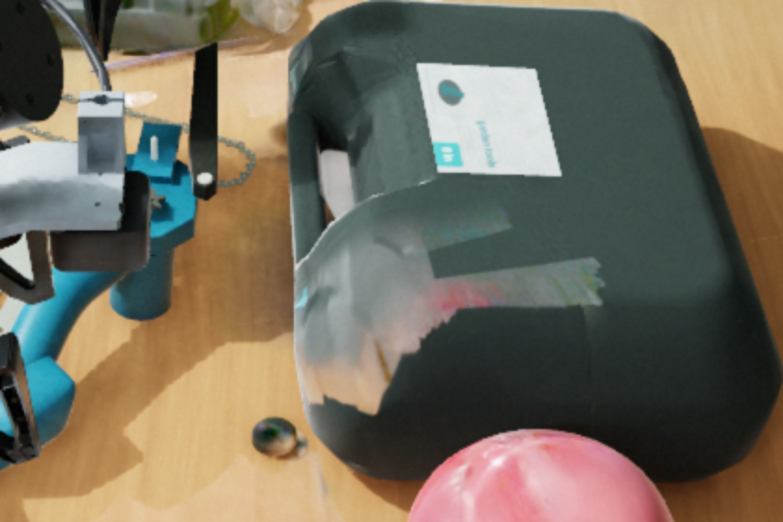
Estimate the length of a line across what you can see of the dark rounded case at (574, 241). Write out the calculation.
Actual span: about 30.3 cm
Edges: (292, 241), (739, 241)
Span in the image = 739 - 292 = 447 px
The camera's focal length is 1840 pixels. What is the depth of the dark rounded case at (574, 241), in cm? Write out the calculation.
Depth = focal length * actual span / span in the image = 1840 * 30.3 / 447 = 124.7 cm
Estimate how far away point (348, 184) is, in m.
1.329
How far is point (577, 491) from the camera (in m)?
1.031
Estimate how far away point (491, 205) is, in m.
1.223
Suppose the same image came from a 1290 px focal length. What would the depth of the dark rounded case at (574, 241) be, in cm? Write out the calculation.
Depth = focal length * actual span / span in the image = 1290 * 30.3 / 447 = 87.4 cm
